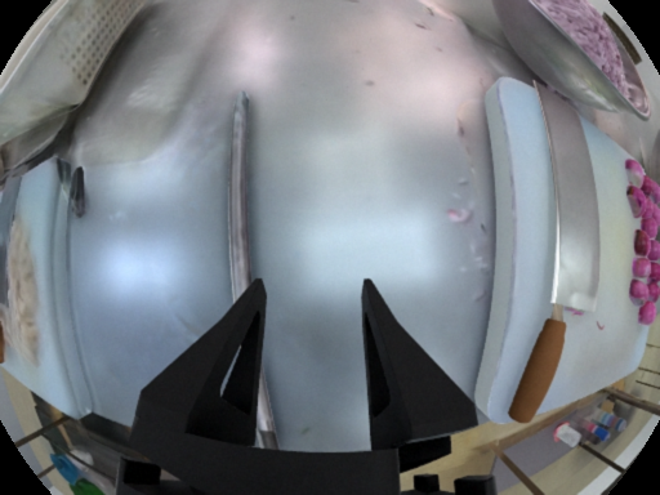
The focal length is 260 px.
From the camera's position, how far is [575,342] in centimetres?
16.3

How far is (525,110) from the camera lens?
17.8cm

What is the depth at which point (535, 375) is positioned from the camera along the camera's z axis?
0.14 m

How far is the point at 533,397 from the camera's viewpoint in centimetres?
13.4

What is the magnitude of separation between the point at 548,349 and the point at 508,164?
0.519 feet

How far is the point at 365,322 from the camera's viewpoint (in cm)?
11.1

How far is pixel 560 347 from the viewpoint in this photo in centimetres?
13.5

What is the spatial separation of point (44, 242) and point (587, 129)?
67.9 cm

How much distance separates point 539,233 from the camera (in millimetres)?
169

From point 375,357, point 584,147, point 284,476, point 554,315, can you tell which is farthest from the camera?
point 584,147

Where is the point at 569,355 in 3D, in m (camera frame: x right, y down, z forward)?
(0.242, 0.109, 0.162)

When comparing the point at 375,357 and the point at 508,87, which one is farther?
the point at 508,87

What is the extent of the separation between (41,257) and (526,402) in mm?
519

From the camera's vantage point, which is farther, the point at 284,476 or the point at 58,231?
the point at 58,231

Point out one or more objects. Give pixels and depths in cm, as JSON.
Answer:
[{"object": "light blue cutting board", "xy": [47, 201], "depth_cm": 17.0}, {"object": "steel cleaver", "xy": [569, 164], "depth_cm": 16.7}]

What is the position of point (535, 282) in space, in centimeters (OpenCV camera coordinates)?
(17.4, 3.0, 16.7)

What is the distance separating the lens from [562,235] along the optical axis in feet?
0.51

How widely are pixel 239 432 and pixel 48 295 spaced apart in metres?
0.30
